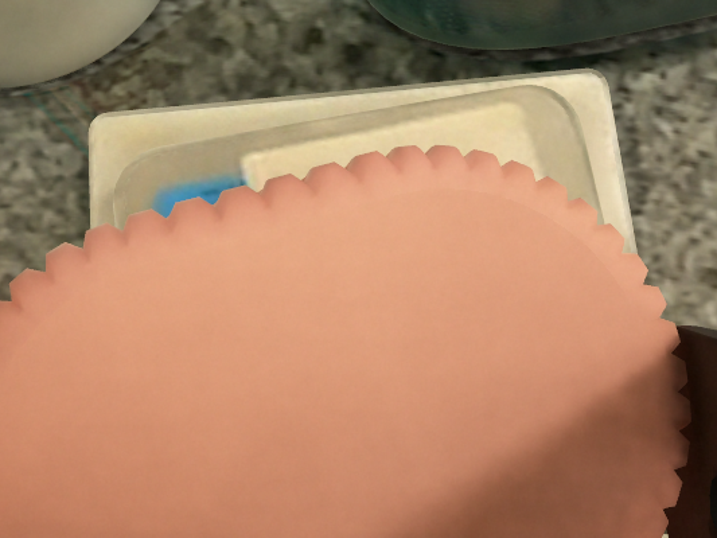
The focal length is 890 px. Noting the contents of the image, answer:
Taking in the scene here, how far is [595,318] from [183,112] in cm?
10.7

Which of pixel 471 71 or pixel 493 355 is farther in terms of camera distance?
pixel 471 71

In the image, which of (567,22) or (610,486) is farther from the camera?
(567,22)

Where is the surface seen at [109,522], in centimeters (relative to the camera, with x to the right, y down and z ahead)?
(-1.8, 1.8, 6.3)

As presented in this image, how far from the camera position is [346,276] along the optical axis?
7.1 cm

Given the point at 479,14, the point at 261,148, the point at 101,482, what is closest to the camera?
the point at 101,482

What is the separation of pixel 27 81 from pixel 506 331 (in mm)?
146

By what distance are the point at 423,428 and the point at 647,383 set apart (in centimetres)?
1.9

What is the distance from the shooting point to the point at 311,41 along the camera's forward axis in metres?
0.191

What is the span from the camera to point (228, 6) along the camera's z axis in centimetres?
19.4

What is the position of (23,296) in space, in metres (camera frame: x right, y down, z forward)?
(-0.025, 0.002, 0.067)

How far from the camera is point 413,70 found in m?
0.190

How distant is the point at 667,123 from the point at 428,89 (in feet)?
0.188

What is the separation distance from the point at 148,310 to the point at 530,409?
31 mm

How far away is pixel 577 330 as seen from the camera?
0.073 meters

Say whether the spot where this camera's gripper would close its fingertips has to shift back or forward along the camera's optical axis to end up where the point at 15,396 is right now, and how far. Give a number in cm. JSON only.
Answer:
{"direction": "back", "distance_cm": 2.0}

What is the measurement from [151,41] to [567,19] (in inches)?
3.44

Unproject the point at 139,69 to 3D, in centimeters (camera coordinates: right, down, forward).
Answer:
(-4.7, -4.3, 19.0)

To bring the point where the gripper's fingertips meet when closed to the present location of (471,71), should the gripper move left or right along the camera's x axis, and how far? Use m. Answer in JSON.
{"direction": "right", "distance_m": 0.028}

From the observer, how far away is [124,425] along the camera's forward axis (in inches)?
2.56

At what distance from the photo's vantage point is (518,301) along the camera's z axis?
73 mm

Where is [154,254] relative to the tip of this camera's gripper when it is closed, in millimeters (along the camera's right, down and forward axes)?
(-12, -12, -15)

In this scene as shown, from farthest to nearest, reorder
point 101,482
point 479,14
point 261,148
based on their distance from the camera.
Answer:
point 479,14 → point 261,148 → point 101,482

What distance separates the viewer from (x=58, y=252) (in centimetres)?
7.0

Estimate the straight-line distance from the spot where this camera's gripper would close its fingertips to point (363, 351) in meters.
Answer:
0.016

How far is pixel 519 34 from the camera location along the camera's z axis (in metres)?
0.177
